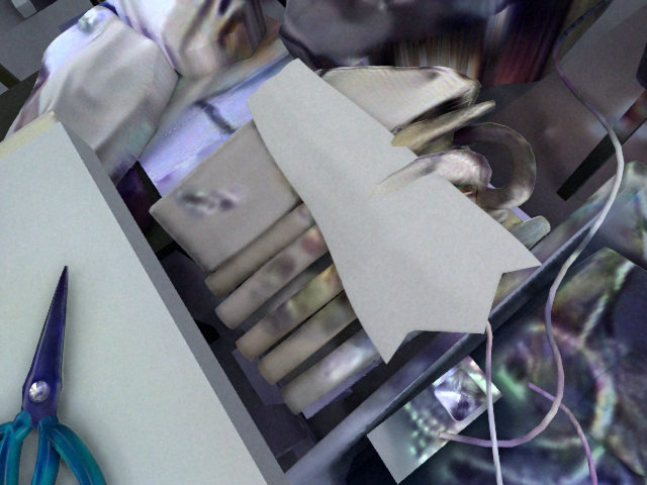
Checking: how far is the teal handled scissors near [35, 407] from my camera right now?
~25.3 cm.

Camera-to-point at [270, 462] range?
~26.1 cm.

Pick the farther one: the point at [194, 19] or the point at [380, 244].
The point at [194, 19].

How far off is the point at [474, 38] from whoever took this picture?
~54.6 cm.

Is the point at [404, 466] set back farther from the camera than the point at [455, 35]?
No.

Judging from the image, how far is the point at [194, 19] from the teal handled scissors near [35, 407]?
~52.5 cm.

The point at [75, 473] is how far from the camera?
~23.6 cm.

